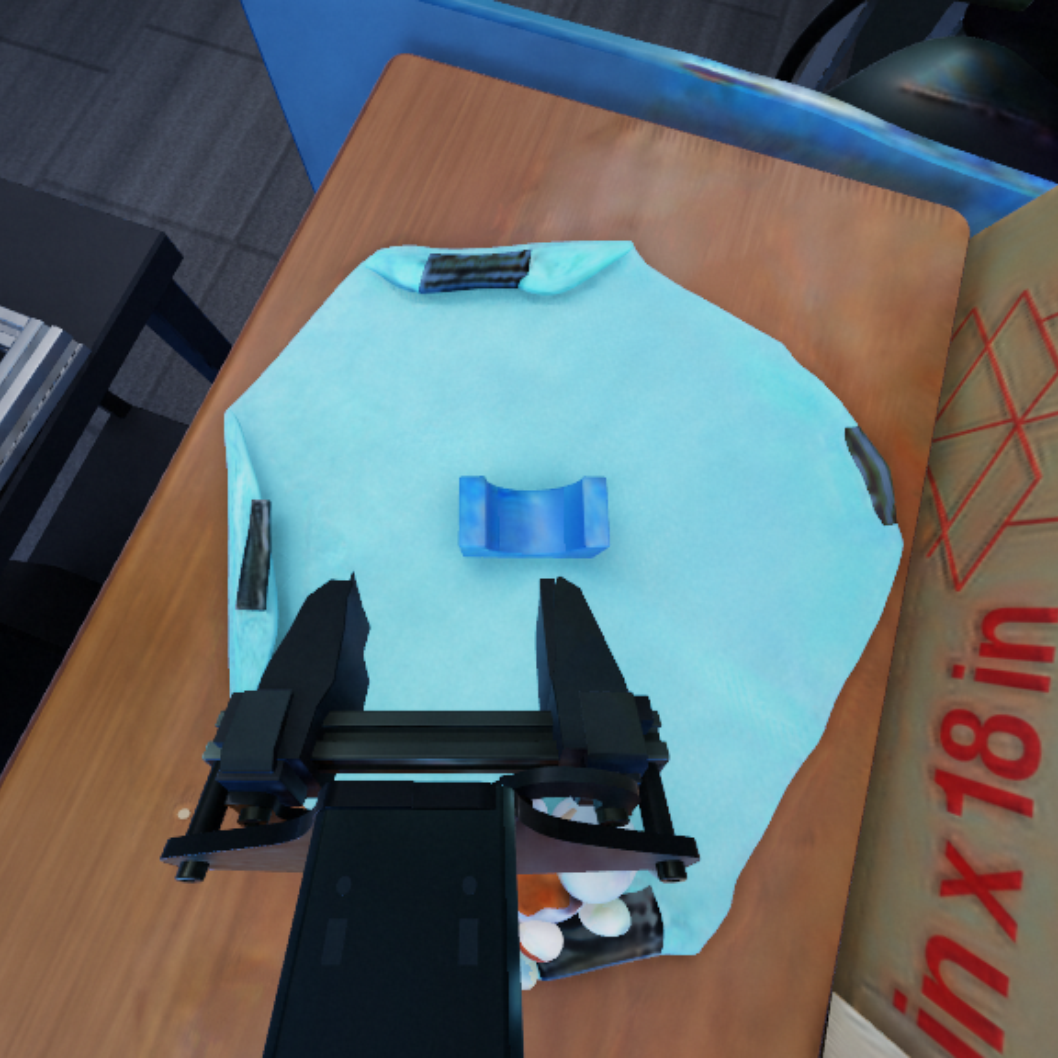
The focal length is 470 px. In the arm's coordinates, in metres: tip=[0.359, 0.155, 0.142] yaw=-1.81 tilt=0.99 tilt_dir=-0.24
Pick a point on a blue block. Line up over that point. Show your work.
Blue block: pixel (500, 515)
Going straight down, the gripper lands at: (461, 605)
Offset right in the picture ≈ 0.017 m
Offset up in the picture ≈ 0.037 m
Picture right, in the arm's axes = (cos(yaw), sin(yaw)) = (cos(-1.81), sin(-1.81)) = (-0.237, -0.972)
Picture up, in the arm's axes = (-sin(yaw), cos(yaw)) = (0.972, -0.237)
Move = offset right × picture right + offset up × picture up = 0.017 × (-0.237, -0.972) + 0.037 × (0.972, -0.237) = (0.032, -0.025) m
Goal = tip + move = (0.359, 0.155) + (0.032, -0.025) = (0.391, 0.130) m
Distance to move = √(0.032² + (-0.025)²) = 0.041 m
Lined up before the move (within 0.02 m)? 0.041 ≥ 0.02, so no
